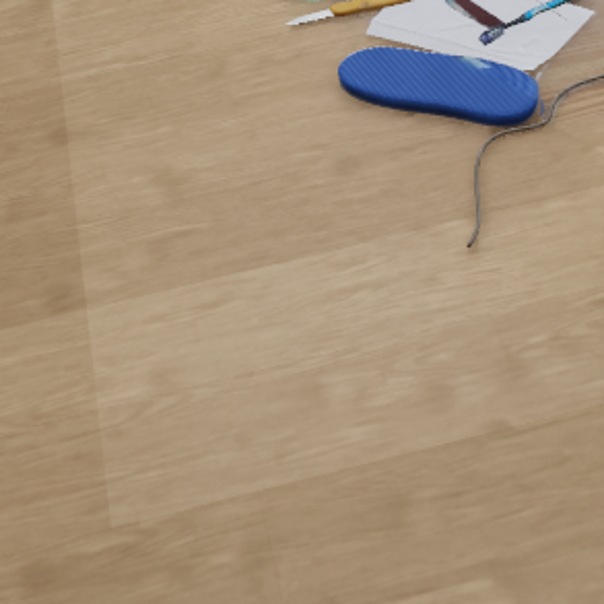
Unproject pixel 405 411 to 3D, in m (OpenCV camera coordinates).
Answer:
(0.098, 0.104, 1.215)

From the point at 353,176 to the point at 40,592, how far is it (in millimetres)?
594

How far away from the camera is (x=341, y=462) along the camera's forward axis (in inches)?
46.60

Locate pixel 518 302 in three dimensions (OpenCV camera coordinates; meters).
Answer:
(0.220, 0.000, 1.294)

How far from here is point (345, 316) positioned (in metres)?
1.31

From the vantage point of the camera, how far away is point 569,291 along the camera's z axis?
4.245 ft

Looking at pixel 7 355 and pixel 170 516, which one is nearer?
pixel 170 516

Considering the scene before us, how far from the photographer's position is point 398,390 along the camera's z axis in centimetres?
123.4

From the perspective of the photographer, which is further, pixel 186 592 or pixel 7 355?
pixel 7 355

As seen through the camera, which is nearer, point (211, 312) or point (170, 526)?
point (170, 526)

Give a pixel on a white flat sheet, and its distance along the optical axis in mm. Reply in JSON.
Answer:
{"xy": [419, 25], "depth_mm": 1652}

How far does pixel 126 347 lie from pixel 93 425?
10.3 centimetres

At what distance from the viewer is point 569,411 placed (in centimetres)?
118.9

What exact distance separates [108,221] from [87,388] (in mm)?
251

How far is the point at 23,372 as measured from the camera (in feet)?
4.33

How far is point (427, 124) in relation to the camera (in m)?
1.51

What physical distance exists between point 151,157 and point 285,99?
0.18 metres

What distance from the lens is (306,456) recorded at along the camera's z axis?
1.19 metres
